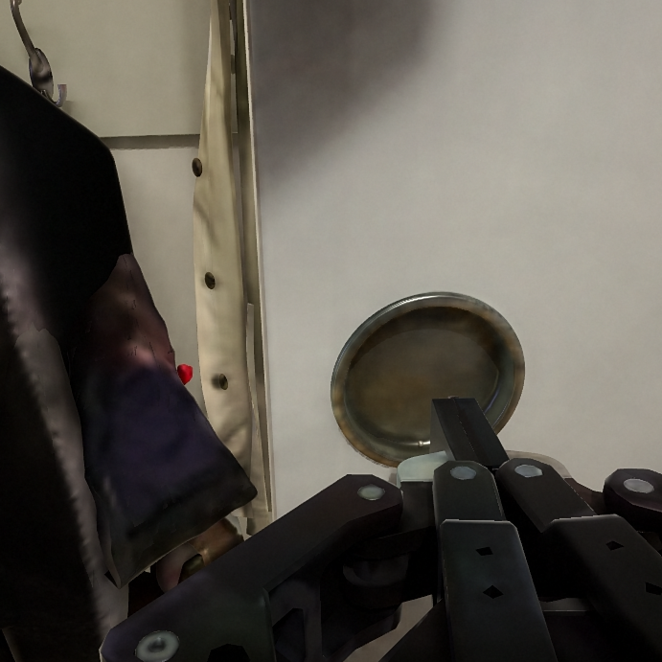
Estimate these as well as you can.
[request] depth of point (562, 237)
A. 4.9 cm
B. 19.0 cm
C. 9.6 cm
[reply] B. 19.0 cm
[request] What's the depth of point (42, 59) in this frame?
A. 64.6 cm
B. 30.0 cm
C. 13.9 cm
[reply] A. 64.6 cm
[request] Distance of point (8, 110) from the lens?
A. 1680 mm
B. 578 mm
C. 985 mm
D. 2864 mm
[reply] B. 578 mm
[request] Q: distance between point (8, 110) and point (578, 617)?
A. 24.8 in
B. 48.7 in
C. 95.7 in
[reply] A. 24.8 in
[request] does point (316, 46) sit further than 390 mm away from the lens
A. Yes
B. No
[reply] B. No
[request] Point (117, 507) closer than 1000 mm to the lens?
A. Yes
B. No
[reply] A. Yes
